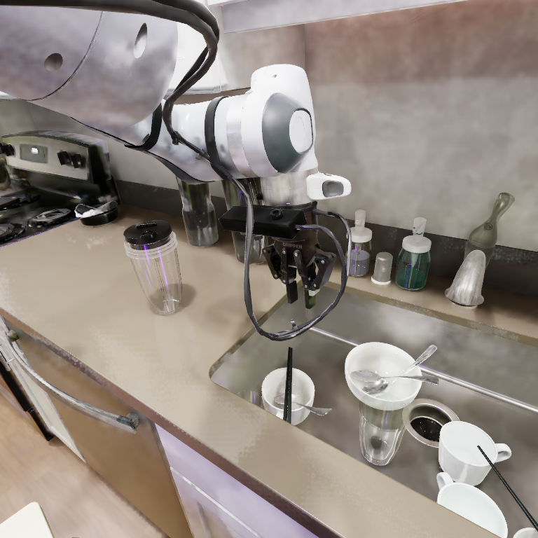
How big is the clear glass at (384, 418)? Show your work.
Actual span ~ 12.9 cm
Opposite edges: (384, 392), (384, 464)
Apparent span = 464 - 392 = 72 px
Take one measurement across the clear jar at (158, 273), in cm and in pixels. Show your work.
Actual span ~ 8.7 cm
Opposite edges: (138, 278), (179, 270)
Apparent span = sqrt((179 - 138)**2 + (278 - 270)**2) = 42 px
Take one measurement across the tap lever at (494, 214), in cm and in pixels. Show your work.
Actual span ~ 11.0 cm
Opposite edges: (478, 247), (505, 192)
Apparent span = sqrt((505 - 478)**2 + (247 - 192)**2) = 61 px
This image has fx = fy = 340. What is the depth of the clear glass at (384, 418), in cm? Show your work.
Depth = focal length * actual span / apparent span = 340 * 12.9 / 72 = 60.9 cm
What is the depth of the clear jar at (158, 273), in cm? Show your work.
Depth = focal length * actual span / apparent span = 340 * 8.7 / 42 = 70.4 cm
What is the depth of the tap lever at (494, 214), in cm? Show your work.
Depth = focal length * actual span / apparent span = 340 * 11.0 / 61 = 61.3 cm
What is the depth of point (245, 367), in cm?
74.1
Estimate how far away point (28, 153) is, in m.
1.567
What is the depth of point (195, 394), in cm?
57.5
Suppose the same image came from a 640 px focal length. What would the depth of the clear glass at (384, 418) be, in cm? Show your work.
Depth = focal length * actual span / apparent span = 640 * 12.9 / 72 = 114.7 cm
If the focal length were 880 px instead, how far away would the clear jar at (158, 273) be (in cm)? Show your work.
Depth = focal length * actual span / apparent span = 880 * 8.7 / 42 = 182.3 cm
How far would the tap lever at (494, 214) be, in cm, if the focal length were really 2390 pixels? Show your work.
Depth = focal length * actual span / apparent span = 2390 * 11.0 / 61 = 431.0 cm
